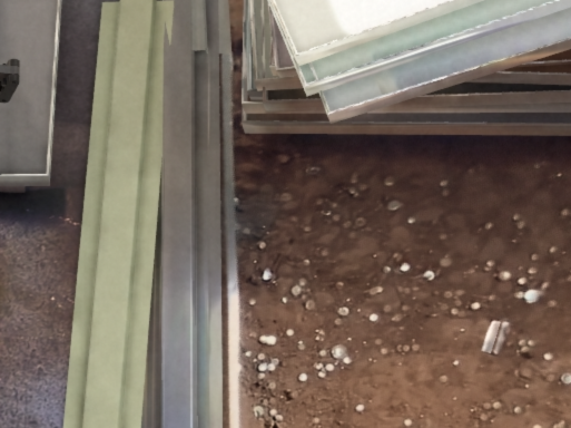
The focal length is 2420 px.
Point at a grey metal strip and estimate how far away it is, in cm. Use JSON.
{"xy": [169, 401], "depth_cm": 249.9}
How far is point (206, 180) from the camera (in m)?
2.625
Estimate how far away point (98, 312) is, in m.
2.548
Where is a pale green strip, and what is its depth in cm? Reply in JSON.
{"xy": [125, 258], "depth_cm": 257.1}
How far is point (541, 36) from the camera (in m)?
2.375
